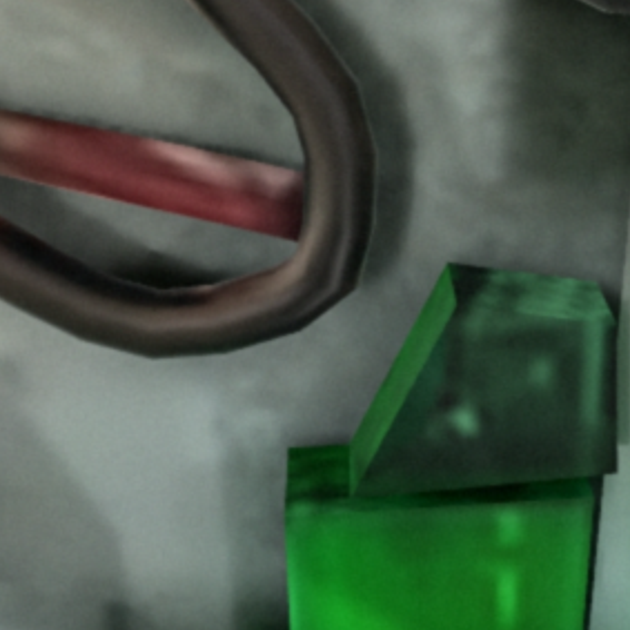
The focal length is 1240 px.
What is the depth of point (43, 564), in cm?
11.0
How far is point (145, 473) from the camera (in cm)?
10.8
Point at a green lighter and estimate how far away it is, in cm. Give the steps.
Position in the image: (424, 519)
Endpoints: (287, 558), (587, 558)
Apparent size = 587 − 287 = 300 px
Actual size ≈ 2.4 cm
Depth = focal length × actual size / apparent size = 1240 × 2.4 / 300 = 9.9 cm
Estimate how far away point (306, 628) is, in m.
0.102
